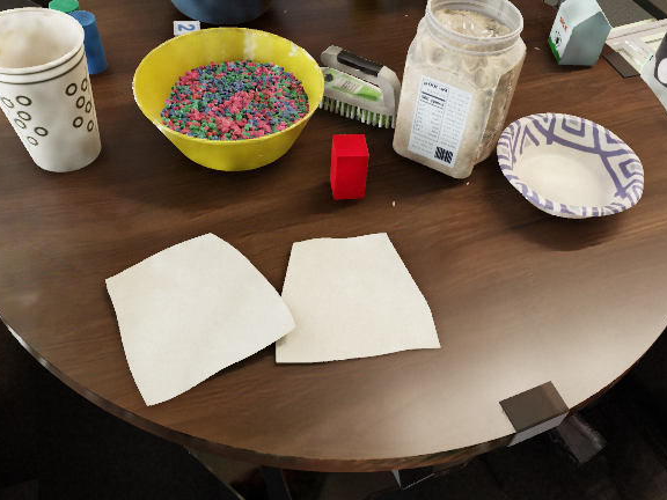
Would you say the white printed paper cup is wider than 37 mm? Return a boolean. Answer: true
